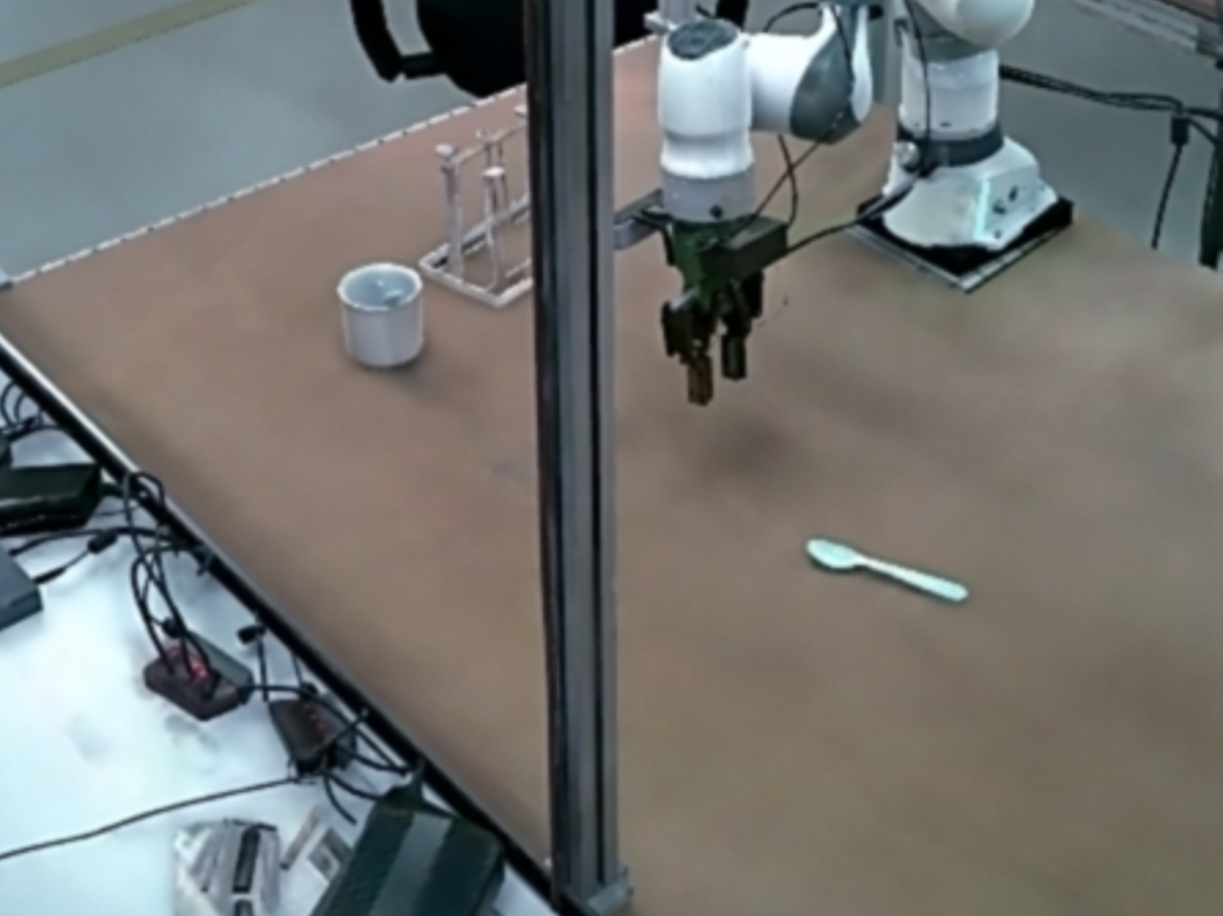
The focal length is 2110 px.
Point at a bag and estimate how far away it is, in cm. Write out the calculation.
Position in the image: (207, 870)
Edges: (173, 885), (279, 885)
Apparent span = 279 − 173 = 106 px
Physical span ≈ 9.0 cm
Depth = focal length × physical span ÷ apparent span = 2110 × 9.0 ÷ 106 = 179.2 cm
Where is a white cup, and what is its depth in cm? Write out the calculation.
Position in the image: (377, 333)
Edges: (379, 263), (379, 366)
Apparent span = 366 − 263 = 103 px
Physical span ≈ 12.3 cm
Depth = focal length × physical span ÷ apparent span = 2110 × 12.3 ÷ 103 = 252.0 cm
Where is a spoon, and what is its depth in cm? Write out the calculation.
Position in the image: (933, 585)
Edges: (806, 548), (967, 594)
Apparent span = √((967 − 806)² + (594 − 548)²) = 167 px
Physical span ≈ 16.2 cm
Depth = focal length × physical span ÷ apparent span = 2110 × 16.2 ÷ 167 = 204.7 cm
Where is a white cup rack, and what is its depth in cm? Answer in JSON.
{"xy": [453, 193], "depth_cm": 247.0}
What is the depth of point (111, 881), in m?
1.799
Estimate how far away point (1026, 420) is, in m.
2.277
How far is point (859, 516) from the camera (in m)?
2.149
